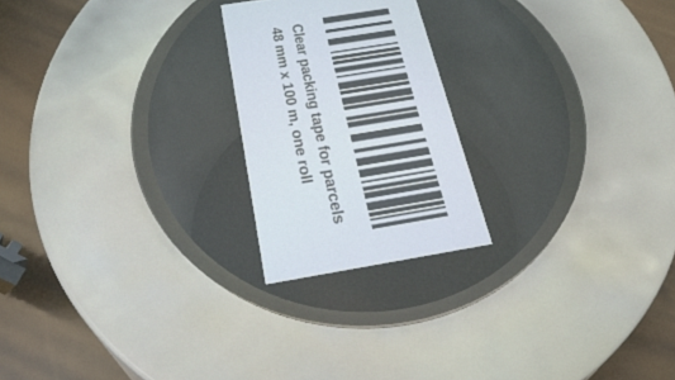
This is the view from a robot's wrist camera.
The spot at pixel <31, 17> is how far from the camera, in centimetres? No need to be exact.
22 cm.
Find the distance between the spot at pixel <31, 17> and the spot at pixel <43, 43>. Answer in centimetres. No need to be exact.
1 cm.
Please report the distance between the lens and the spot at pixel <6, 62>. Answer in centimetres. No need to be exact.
21 cm.
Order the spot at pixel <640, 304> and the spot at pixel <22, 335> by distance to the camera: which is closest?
The spot at pixel <640, 304>.
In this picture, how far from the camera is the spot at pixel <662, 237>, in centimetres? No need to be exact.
13 cm.
